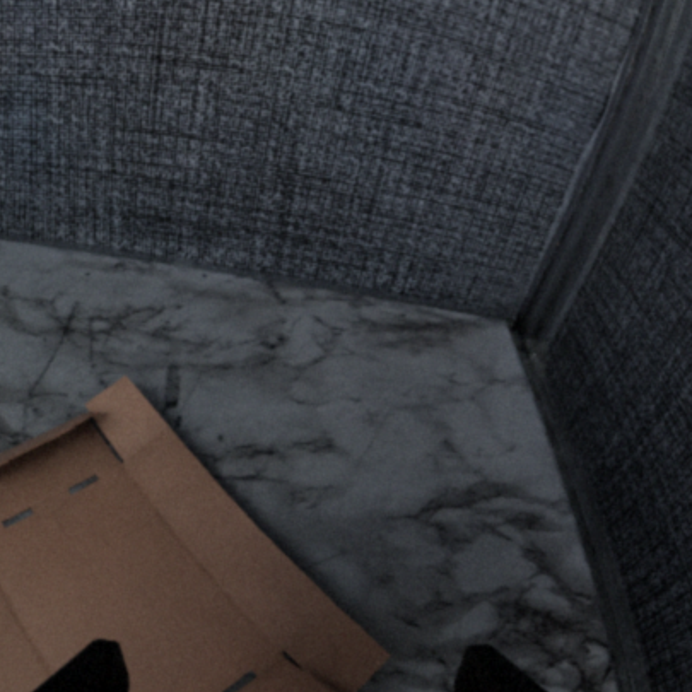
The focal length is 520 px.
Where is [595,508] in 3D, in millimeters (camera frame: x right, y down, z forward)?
(223, 146, 412)

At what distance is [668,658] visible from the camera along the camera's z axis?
278 millimetres

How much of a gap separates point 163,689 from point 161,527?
0.092 meters

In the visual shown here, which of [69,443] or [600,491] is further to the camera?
[600,491]

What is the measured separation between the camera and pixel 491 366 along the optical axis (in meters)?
0.442

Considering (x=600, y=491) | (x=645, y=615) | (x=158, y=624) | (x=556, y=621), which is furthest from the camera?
(x=600, y=491)

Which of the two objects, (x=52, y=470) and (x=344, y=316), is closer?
(x=52, y=470)

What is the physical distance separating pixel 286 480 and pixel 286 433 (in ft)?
0.125

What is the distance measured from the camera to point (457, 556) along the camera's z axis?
29.6cm

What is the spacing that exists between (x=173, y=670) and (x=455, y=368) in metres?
0.313

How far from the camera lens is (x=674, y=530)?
313mm

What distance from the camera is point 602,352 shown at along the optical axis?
0.441 metres

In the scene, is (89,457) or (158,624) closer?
(158,624)

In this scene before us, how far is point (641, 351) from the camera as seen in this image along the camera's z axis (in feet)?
1.264

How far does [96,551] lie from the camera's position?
242 mm

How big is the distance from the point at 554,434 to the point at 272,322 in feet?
0.853

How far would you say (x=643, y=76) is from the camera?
349 mm

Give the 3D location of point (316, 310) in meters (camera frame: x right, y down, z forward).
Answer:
(-0.025, -0.031, 0.446)

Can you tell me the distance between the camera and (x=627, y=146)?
0.398 metres

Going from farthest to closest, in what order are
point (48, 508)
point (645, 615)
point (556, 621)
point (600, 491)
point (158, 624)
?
1. point (600, 491)
2. point (645, 615)
3. point (556, 621)
4. point (48, 508)
5. point (158, 624)

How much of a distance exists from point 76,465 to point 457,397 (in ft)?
0.919

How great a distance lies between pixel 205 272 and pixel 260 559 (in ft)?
0.907

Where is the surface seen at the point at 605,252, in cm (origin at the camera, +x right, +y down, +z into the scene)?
(25.0, -8.6, 45.0)
